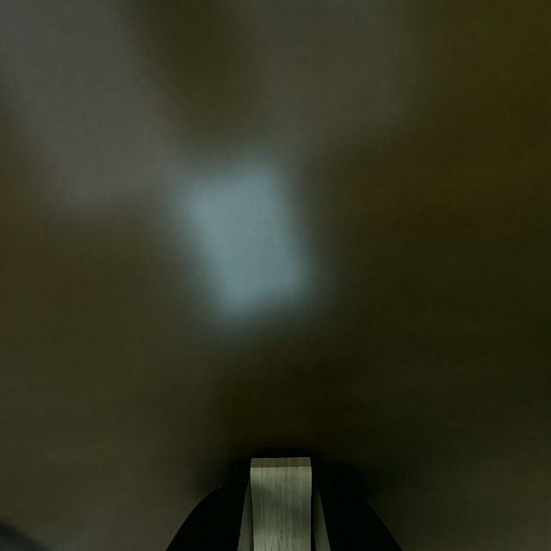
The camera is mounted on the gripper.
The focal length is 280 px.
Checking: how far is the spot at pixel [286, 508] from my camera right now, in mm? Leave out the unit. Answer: 90
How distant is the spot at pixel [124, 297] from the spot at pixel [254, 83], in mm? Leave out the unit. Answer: 62
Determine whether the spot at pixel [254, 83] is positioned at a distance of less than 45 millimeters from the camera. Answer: no
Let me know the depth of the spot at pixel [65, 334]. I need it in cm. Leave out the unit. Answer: 7.9
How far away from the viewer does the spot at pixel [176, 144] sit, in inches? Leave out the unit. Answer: 2.5
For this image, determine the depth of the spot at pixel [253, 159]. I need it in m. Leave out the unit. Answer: 0.065
